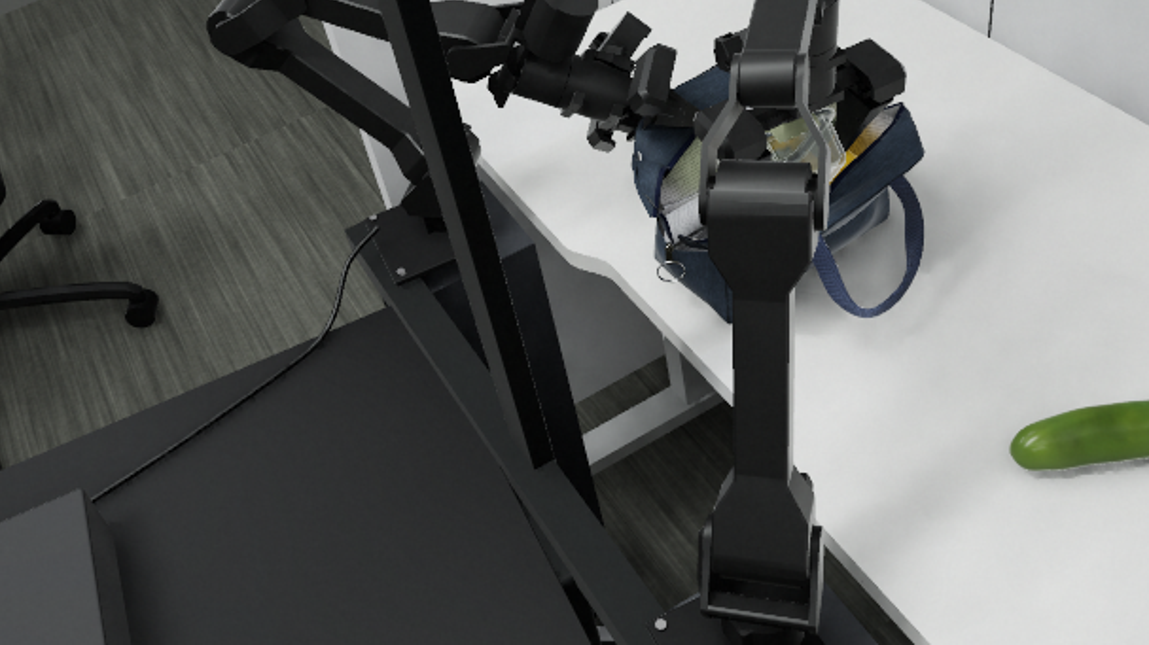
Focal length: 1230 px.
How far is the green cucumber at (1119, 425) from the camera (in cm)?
98.0
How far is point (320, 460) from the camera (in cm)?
119.9
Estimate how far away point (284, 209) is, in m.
2.75
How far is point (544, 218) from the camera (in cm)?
140.2
